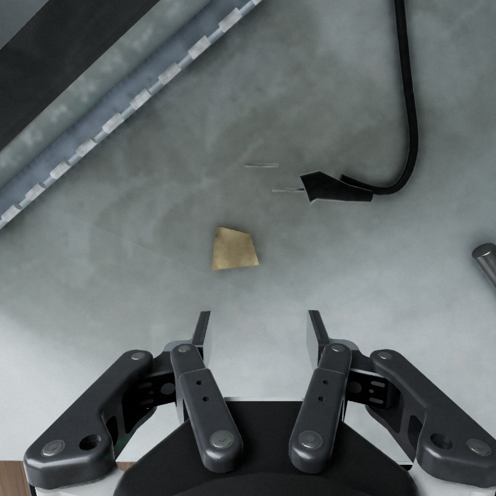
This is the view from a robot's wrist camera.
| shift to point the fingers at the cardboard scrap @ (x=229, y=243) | 2cm left, 3cm up |
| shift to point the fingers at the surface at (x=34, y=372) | 18cm left, 8cm down |
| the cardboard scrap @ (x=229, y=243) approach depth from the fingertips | 7cm |
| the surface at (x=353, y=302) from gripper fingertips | 11cm |
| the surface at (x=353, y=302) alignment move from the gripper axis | 8cm right, 2cm down |
